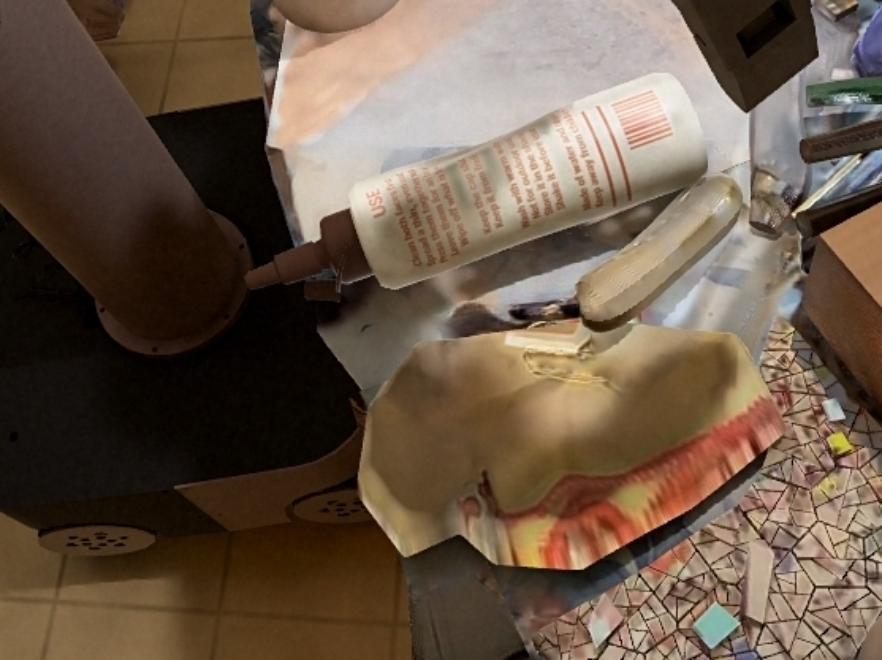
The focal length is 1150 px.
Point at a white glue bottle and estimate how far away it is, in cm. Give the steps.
Location: (593, 136)
Opposite edges: (361, 242), (698, 119)
Size in the image = √((698 - 361)² + (242 - 119)²) = 359 px
Physical size ≈ 18.4 cm
Distance = focal length × physical size / size in the image = 1150 × 18.4 / 359 = 58.9 cm
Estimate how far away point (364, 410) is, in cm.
61.4
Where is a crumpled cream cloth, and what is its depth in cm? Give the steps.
Location: (490, 412)
Opposite edges: (362, 446), (769, 446)
Size in the image = 769 - 362 = 407 px
Physical size ≈ 19.7 cm
Distance = focal length × physical size / size in the image = 1150 × 19.7 / 407 = 55.7 cm
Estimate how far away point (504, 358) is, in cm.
58.7
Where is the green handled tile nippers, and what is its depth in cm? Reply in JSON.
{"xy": [868, 87], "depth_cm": 61.5}
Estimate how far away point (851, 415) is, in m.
0.558
